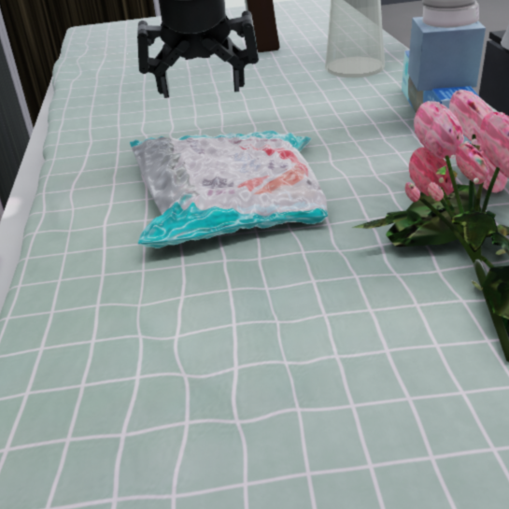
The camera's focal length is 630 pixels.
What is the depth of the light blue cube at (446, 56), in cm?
82.5
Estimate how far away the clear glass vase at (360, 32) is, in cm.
99.2
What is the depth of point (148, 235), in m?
0.629
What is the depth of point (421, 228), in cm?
61.3
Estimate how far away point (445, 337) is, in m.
0.504
